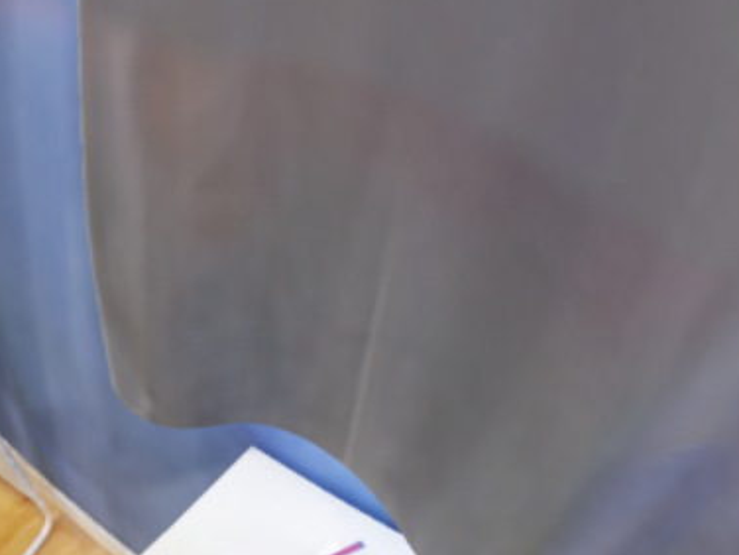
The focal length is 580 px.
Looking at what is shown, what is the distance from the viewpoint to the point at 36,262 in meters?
0.727

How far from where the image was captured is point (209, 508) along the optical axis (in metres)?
0.578

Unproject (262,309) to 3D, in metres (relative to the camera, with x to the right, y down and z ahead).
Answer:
(-0.084, 0.026, 0.451)

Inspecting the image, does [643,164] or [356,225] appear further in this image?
[356,225]

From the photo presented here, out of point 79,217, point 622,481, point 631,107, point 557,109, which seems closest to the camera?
point 631,107

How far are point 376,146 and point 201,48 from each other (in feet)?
0.415

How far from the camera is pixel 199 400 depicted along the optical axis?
1.591 ft

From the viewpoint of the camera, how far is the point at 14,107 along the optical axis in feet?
1.956

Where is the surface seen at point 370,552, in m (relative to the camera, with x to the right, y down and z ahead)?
(0.010, 0.297, 0.583)

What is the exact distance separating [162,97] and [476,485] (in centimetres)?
32.6

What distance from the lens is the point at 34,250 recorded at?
71.6 cm

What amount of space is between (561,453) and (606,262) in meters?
0.117

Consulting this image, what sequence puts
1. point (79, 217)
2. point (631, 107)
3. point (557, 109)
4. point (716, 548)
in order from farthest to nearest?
point (79, 217)
point (716, 548)
point (557, 109)
point (631, 107)

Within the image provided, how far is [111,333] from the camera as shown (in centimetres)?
45.4

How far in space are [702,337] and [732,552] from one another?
26.1cm

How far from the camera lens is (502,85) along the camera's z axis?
11.56 inches

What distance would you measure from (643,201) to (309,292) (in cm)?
26.5

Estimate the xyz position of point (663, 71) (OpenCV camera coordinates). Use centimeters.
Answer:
(12.8, -8.4, 21.6)

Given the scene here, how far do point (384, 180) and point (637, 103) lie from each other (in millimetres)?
180

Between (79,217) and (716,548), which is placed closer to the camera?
(716,548)

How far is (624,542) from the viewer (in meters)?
0.390

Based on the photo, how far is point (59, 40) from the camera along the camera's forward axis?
20.14 inches
